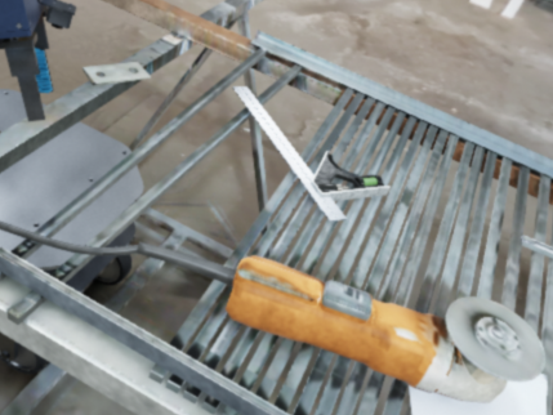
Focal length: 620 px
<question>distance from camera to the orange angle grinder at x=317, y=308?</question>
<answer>58.2 centimeters</answer>
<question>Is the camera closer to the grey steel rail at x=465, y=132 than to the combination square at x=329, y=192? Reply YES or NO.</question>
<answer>NO</answer>
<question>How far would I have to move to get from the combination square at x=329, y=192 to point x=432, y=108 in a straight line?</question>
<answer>35.2 centimeters</answer>
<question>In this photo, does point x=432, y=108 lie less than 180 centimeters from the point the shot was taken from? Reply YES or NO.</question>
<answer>YES</answer>
